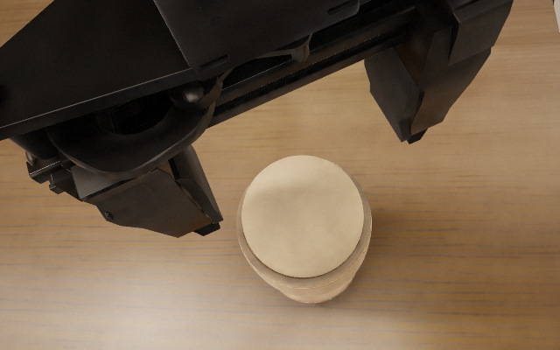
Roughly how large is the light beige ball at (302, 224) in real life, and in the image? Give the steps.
Actual size ≈ 3.9 cm
Opposite edges: (302, 155), (302, 277)
Apparent size = 277 − 155 = 122 px
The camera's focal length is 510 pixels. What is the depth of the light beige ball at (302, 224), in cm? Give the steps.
Depth = focal length × actual size ÷ apparent size = 510 × 3.9 ÷ 122 = 16.3 cm
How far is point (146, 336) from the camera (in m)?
0.224
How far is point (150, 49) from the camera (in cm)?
7.9
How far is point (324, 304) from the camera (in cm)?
22.0
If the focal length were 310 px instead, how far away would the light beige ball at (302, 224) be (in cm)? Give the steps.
Depth = focal length × actual size ÷ apparent size = 310 × 3.9 ÷ 122 = 9.9 cm
